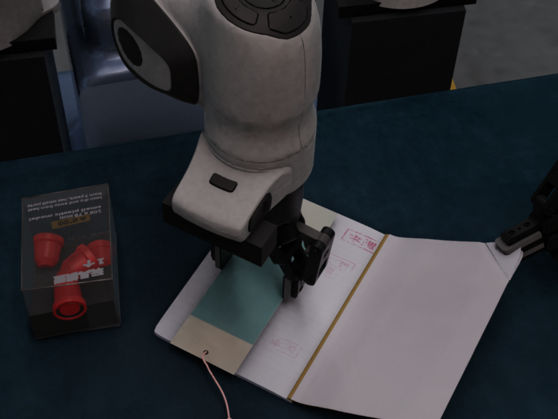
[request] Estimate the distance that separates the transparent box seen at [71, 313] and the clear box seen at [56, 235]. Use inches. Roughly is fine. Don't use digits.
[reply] Three inches.
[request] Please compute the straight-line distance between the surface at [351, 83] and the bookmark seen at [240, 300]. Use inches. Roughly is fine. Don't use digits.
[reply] Eighteen inches.
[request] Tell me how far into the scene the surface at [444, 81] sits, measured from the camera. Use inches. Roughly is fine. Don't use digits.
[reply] Fifty-four inches.
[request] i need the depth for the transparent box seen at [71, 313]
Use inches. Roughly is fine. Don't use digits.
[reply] Thirty-eight inches.
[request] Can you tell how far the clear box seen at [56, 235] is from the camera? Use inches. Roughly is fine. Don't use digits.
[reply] Thirty-eight inches.
